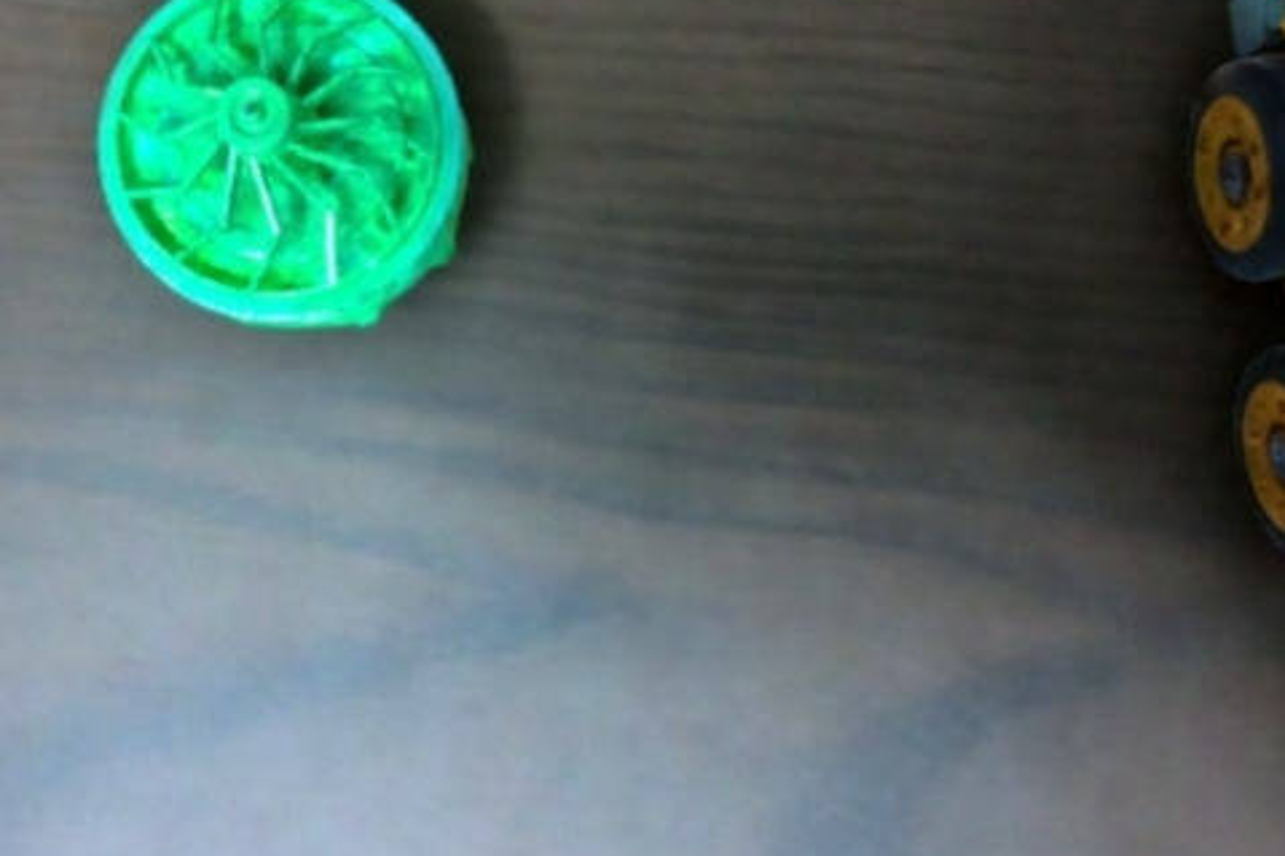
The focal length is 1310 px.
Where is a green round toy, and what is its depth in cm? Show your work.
Position in the image: (261, 95)
Endpoints: (99, 144), (469, 144)
Apparent span = 469 - 99 = 370 px
Physical span ~ 5.2 cm
Distance = focal length * physical span / apparent span = 1310 * 5.2 / 370 = 18.4 cm
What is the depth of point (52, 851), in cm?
20.1
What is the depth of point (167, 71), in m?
0.179
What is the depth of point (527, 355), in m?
0.205
